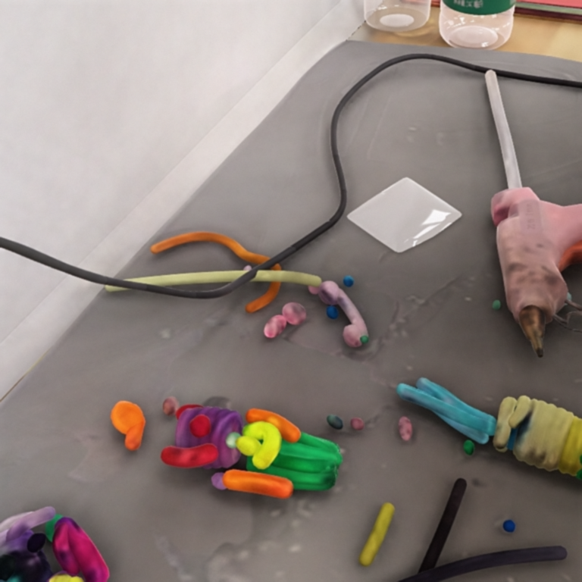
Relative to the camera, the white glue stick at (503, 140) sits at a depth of 55 centimeters.
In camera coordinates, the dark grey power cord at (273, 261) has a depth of 48 centimeters.
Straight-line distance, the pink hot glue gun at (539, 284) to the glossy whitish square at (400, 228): 10 centimeters.
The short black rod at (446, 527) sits 35 centimeters from the camera.
